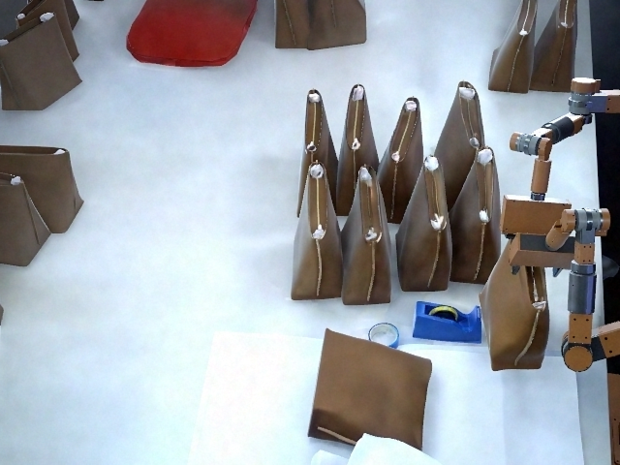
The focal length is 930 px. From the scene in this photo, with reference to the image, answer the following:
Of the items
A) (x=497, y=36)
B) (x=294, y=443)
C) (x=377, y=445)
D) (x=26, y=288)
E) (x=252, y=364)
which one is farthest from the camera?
(x=497, y=36)

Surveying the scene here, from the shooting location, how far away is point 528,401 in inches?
97.37

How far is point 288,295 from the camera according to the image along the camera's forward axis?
2.779 meters

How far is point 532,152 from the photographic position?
2226mm

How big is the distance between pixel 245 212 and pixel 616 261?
1.764 m

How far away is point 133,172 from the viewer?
3213 mm

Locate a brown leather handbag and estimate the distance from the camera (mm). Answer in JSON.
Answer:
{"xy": [522, 319], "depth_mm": 2232}

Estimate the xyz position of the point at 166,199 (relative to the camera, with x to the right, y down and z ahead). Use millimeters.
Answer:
(-482, -112, 3110)

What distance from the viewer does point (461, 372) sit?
8.360ft

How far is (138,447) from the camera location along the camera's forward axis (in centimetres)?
240.6

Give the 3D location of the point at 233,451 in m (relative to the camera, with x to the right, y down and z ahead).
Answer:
(-0.195, 0.562, 2.380)

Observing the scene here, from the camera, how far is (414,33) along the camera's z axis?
12.552 feet

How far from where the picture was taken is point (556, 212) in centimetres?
225.1

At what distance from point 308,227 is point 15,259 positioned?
95.9 centimetres

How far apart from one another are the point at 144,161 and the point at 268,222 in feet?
1.809

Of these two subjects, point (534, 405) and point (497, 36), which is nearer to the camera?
point (534, 405)

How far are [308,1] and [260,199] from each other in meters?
1.031

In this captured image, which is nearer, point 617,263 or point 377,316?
point 377,316
